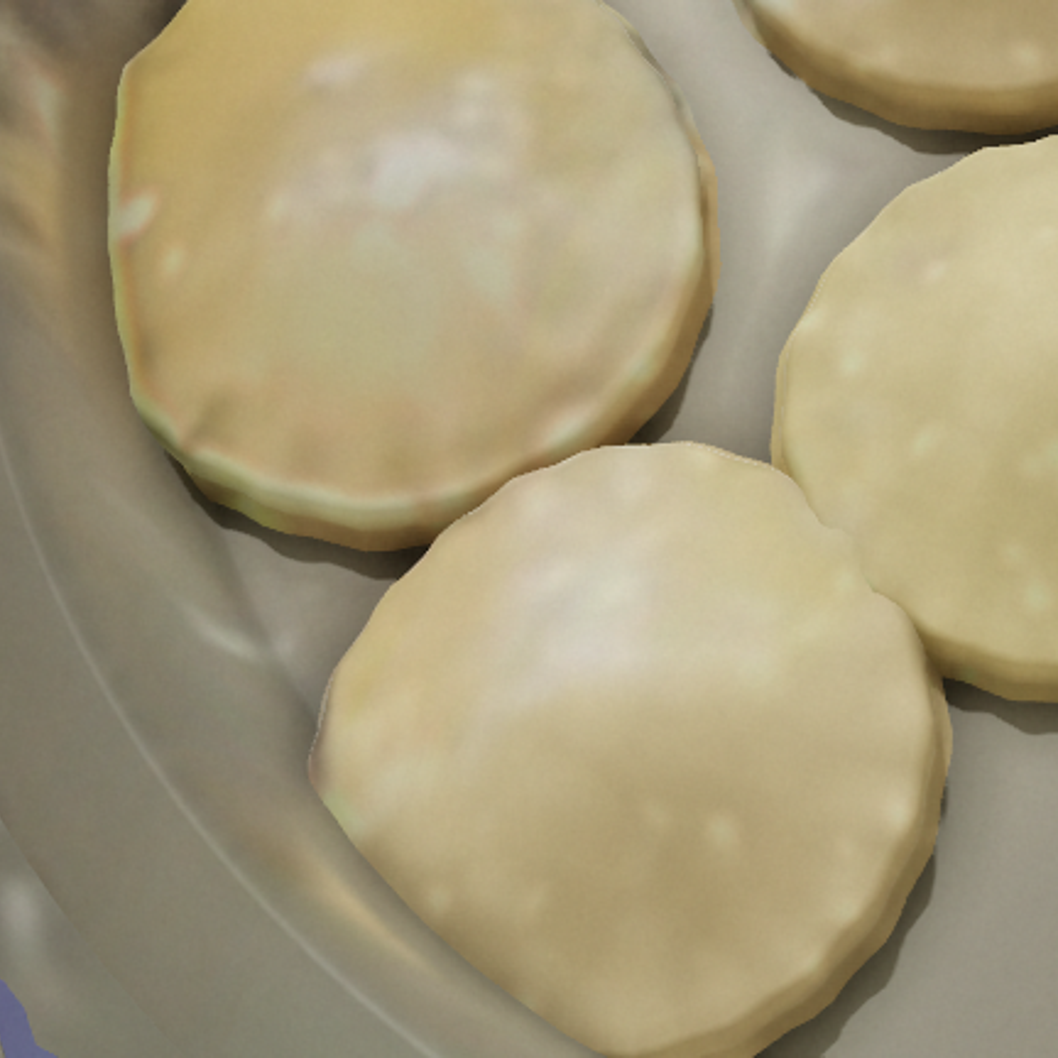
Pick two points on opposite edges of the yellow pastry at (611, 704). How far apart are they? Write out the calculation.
True size ≈ 5.0 cm
Endpoints: (440, 533), (866, 959)
Size in pixels = √((866 − 440)² + (959 − 533)²) = 602 px
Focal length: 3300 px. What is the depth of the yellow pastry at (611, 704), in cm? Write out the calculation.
Depth = focal length × true size / size in pixels = 3300 × 5.0 / 602 = 27.4 cm
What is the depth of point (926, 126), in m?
0.285
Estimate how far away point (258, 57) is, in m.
0.286
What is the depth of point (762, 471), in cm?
27.0
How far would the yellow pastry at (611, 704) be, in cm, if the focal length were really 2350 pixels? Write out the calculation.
Depth = focal length × true size / size in pixels = 2350 × 5.0 / 602 = 19.5 cm
